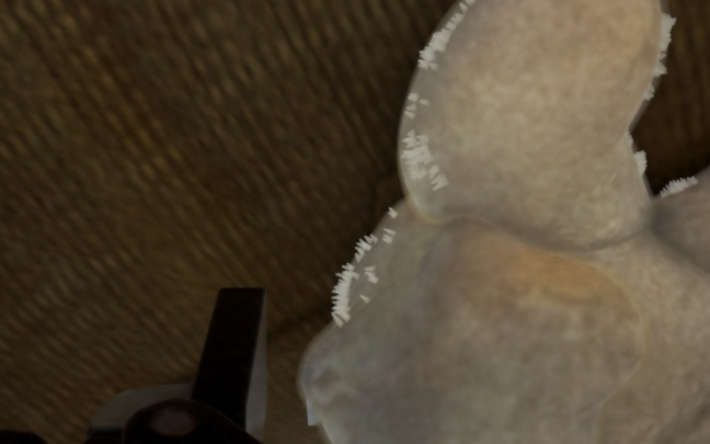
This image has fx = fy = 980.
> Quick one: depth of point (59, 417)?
The camera is 25.7 centimetres from point (59, 417).
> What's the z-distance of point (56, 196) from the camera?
About 21.5 centimetres from the camera.
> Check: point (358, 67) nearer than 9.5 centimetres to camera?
no
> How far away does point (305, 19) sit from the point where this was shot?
Looks like 19.4 centimetres.
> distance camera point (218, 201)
Its depth is about 22.1 centimetres.
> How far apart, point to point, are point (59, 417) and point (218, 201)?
The distance is about 8.1 centimetres.
